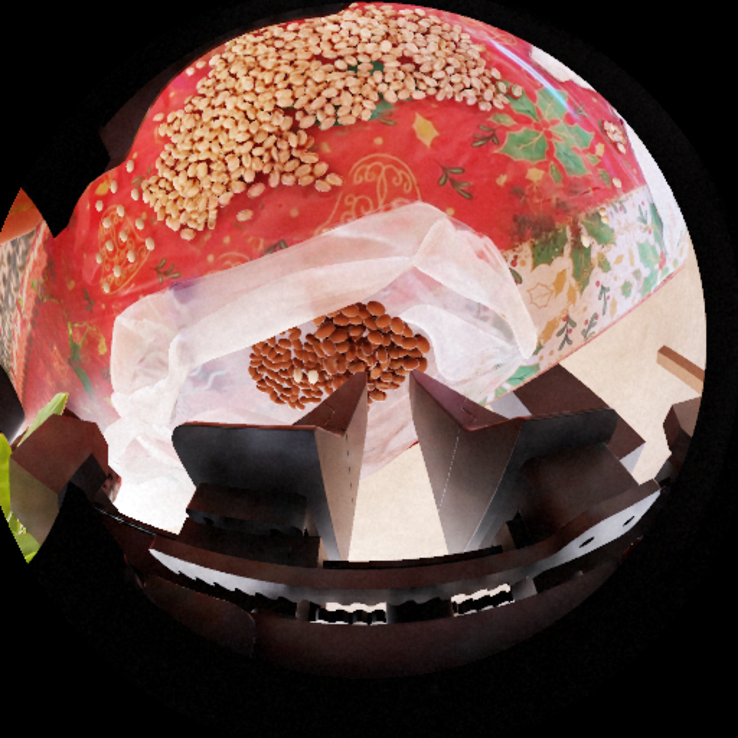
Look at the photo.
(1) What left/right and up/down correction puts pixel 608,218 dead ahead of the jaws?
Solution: 16.4 cm right, 10.0 cm up
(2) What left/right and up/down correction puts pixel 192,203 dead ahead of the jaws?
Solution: 10.9 cm left, 9.1 cm up
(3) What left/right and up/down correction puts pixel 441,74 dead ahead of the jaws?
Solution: 3.4 cm right, 16.8 cm up
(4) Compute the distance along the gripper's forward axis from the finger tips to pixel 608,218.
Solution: 5.0 cm
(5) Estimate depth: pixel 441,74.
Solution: 8.3 cm
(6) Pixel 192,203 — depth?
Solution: 11.2 cm
